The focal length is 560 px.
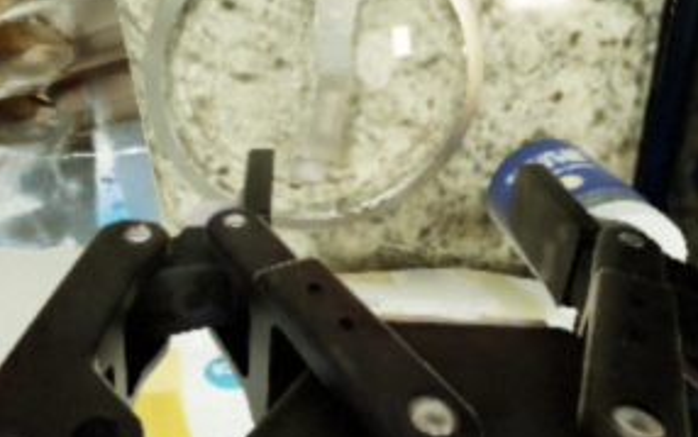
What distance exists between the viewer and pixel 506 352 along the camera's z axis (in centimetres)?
9.6

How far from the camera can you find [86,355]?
3.18 inches

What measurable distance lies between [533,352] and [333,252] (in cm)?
26.1

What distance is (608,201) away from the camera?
27.8cm

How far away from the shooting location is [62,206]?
575 mm

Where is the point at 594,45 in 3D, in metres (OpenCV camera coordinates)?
(0.132, -0.097, 0.304)

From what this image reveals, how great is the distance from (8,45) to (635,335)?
655 millimetres

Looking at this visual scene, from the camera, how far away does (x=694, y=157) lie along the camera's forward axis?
0.308 metres

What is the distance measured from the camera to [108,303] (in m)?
0.090

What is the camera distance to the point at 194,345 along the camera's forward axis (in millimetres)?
308

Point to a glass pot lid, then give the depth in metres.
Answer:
(306, 15), 0.254 metres

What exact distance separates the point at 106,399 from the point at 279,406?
0.023 m

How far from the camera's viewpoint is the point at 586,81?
0.316 meters

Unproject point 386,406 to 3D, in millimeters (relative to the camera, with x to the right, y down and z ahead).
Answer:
(4, 22, 74)

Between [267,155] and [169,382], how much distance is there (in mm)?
215
